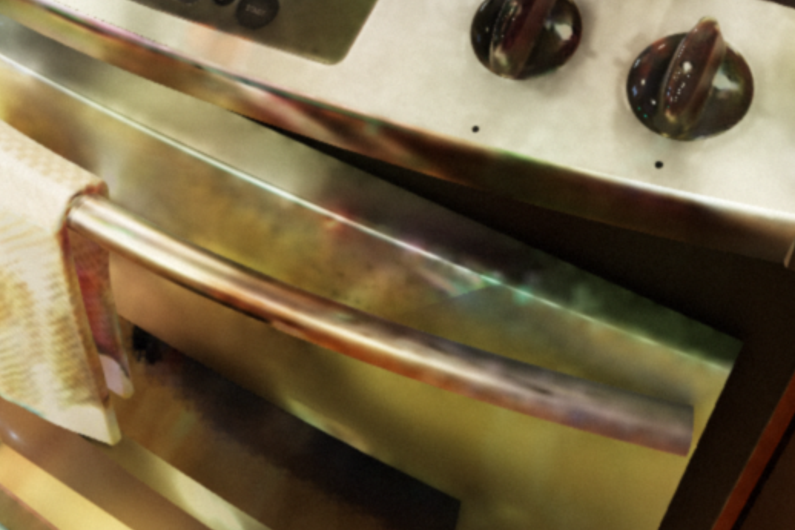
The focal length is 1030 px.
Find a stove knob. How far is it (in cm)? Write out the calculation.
Location: (666, 91)
Edges: (635, 115), (745, 58)
Size in the image = √((745 - 635)² + (115 - 58)²) = 124 px
Real size ≈ 5.1 cm
Distance from the camera = focal length × real size / size in the image = 1030 × 5.1 / 124 = 42.4 cm
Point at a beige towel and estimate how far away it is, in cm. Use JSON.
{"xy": [19, 251], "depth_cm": 70.2}
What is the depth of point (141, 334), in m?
0.843
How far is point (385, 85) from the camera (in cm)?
48.8
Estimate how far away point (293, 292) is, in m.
0.607
